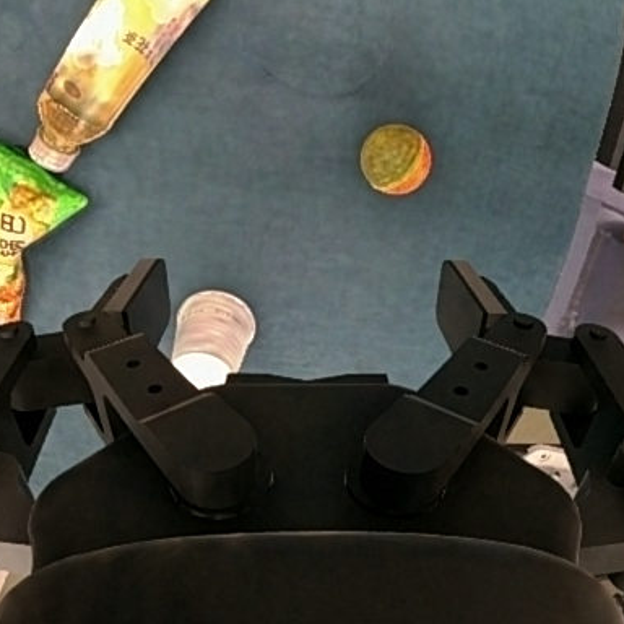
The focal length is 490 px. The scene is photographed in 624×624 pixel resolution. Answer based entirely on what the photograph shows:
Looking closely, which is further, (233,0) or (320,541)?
(233,0)

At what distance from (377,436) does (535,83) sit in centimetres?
38.5

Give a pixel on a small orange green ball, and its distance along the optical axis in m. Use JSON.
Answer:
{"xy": [387, 168], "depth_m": 0.332}

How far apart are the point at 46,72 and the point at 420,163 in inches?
12.19

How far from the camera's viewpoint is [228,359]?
0.392 meters

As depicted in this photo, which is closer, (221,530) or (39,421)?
(221,530)

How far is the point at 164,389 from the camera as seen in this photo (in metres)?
0.077

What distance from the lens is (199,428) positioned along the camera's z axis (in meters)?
0.065

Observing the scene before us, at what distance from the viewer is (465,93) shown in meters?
0.349

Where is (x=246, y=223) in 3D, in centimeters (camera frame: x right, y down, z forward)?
(-5.6, -7.5, 40.7)

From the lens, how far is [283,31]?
0.323 metres

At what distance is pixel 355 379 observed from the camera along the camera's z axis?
0.092m

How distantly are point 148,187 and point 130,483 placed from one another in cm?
36.4

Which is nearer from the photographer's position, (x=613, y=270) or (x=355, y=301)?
(x=355, y=301)

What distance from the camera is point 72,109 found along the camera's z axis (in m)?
0.294

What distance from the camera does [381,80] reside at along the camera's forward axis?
13.55 inches

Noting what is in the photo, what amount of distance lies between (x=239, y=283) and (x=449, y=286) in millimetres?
317

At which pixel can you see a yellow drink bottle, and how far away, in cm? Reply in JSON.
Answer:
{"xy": [121, 60], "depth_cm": 27.9}

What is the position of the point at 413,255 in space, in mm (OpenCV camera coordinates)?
(90, -49, 426)
